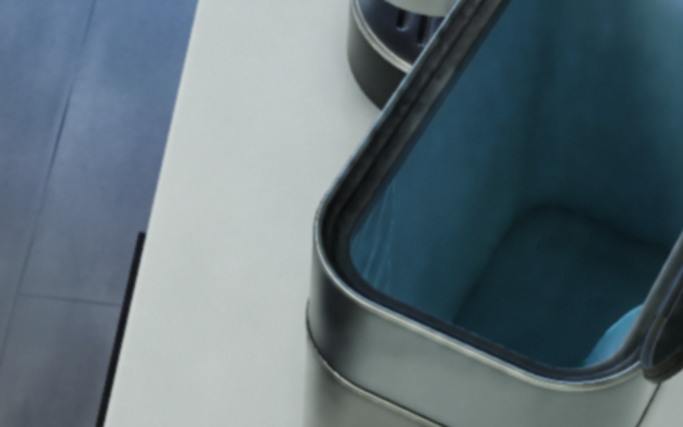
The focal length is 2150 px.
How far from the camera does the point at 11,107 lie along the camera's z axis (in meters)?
2.145

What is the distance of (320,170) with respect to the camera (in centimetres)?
99.3

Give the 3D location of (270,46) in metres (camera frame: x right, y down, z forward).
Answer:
(-0.034, -0.081, 1.040)

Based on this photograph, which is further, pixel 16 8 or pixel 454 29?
pixel 16 8

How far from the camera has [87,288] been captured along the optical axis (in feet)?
6.597

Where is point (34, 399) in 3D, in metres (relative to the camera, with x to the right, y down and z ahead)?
(-0.276, 0.167, 1.931)

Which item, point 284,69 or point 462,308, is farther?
point 284,69

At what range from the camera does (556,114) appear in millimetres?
925

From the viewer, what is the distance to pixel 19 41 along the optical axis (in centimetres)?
220.1

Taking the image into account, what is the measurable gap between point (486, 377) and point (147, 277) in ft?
0.994

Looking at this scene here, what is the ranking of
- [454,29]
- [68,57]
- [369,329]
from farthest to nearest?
[68,57] > [454,29] > [369,329]

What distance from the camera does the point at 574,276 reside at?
954mm

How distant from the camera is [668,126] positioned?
35.63 inches

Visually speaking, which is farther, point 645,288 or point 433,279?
point 645,288

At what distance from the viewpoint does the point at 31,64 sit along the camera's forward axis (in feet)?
7.159

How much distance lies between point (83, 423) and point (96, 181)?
0.914 ft

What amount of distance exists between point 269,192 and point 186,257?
0.053 m

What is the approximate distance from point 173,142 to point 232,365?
0.420 ft

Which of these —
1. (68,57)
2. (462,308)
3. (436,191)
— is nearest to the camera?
(436,191)

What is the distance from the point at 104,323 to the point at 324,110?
3.296 ft

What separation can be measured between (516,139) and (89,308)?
1137 mm

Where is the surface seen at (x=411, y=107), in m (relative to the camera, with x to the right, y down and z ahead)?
(0.024, -0.037, 0.740)

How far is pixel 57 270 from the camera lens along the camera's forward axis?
6.633ft
